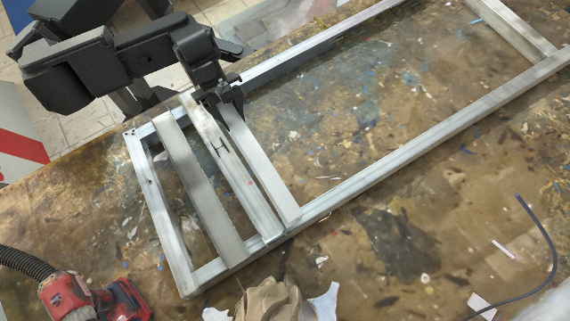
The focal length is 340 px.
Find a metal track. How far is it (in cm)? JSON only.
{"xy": [194, 171], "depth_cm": 82.8}
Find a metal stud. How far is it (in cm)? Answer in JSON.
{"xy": [238, 176], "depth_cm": 77.7}
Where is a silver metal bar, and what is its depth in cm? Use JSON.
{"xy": [165, 233], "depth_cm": 76.9}
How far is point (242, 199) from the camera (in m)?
0.752
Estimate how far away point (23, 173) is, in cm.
184.2
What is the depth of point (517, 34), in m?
0.960
